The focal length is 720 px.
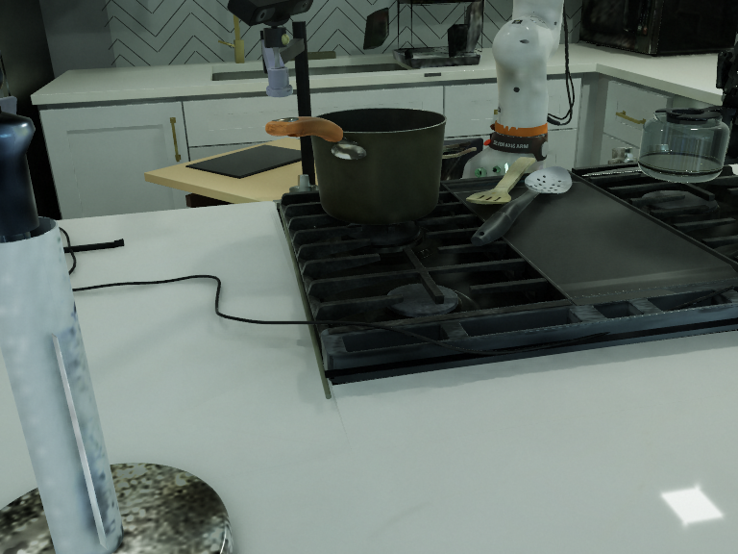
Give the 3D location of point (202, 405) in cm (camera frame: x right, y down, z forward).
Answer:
(-15.0, 11.5, 64.1)

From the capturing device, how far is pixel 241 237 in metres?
1.038

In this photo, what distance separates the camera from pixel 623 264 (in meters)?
0.836

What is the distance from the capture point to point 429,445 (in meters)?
0.578

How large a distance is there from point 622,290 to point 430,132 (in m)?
0.324

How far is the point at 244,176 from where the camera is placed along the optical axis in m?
2.031

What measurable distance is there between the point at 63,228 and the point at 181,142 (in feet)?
4.701

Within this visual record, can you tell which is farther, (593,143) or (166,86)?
(593,143)

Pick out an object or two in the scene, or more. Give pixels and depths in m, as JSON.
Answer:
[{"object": "clear jar", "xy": [667, 155], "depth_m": 1.054}, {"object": "thin black rectangular slab", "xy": [253, 161], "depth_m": 2.183}, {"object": "dark-handled utensil", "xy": [553, 174], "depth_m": 1.159}, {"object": "stovetop", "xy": [531, 289], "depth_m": 0.791}, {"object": "pot", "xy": [387, 175], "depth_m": 0.934}]

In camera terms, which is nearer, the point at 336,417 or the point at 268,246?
the point at 336,417

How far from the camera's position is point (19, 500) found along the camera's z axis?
0.508 m

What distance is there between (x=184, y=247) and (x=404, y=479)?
0.579 m

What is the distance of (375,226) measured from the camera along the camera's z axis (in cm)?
106.0

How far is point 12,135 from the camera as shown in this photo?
0.345 metres

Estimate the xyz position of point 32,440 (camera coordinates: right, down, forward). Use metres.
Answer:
(-0.193, 0.093, 0.409)

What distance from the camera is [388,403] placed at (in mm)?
636

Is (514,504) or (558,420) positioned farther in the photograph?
(558,420)

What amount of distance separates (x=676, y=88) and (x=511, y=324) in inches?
68.74
